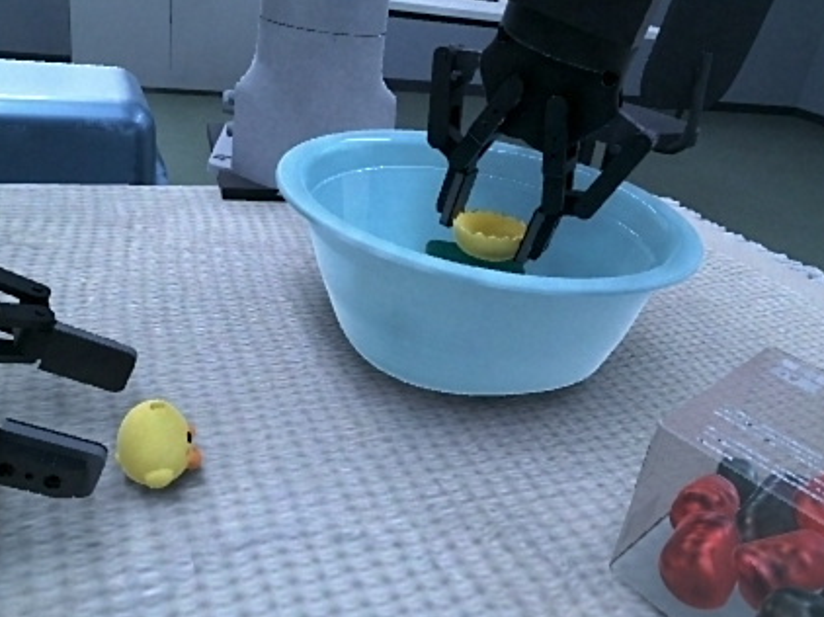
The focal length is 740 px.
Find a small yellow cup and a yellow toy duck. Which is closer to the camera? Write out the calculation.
Small yellow cup: pixel (481, 227), depth ~ 48.1 cm
Yellow toy duck: pixel (153, 459), depth ~ 30.3 cm
Depths: 30.3 < 48.1
Closer to the camera: yellow toy duck
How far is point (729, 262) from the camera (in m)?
0.679
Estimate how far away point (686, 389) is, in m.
0.461
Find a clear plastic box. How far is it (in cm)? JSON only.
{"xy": [762, 555], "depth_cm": 25.5}
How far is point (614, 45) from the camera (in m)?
0.370
